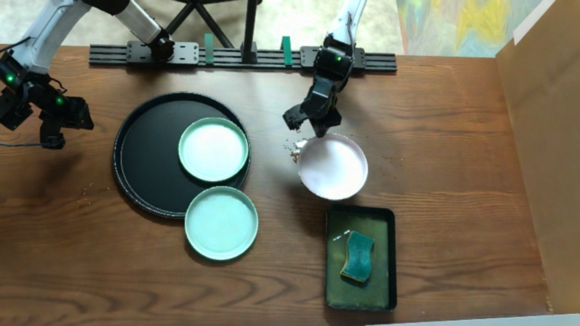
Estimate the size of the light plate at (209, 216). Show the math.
Real size ≈ 18.5 cm
Endpoints: (195, 248), (247, 196)
Apparent size = √((247 - 195)² + (248 - 196)²) = 74 px
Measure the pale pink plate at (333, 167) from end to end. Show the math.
Real size ≈ 18.5 cm
Endpoints: (296, 166), (367, 166)
Apparent size = 367 - 296 = 71 px
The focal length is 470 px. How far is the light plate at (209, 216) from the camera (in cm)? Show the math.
Distance = focal length · real size / apparent size = 470 · 18.5 / 74 = 117.5 cm
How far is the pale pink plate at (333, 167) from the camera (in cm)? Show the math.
Distance = focal length · real size / apparent size = 470 · 18.5 / 71 = 122.5 cm
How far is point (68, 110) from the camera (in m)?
1.100
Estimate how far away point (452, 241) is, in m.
1.313
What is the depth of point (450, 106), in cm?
145.9
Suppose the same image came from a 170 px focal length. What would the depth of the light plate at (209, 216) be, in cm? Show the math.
Distance = focal length · real size / apparent size = 170 · 18.5 / 74 = 42.5 cm
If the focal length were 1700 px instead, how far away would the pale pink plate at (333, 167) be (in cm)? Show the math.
Distance = focal length · real size / apparent size = 1700 · 18.5 / 71 = 443.0 cm
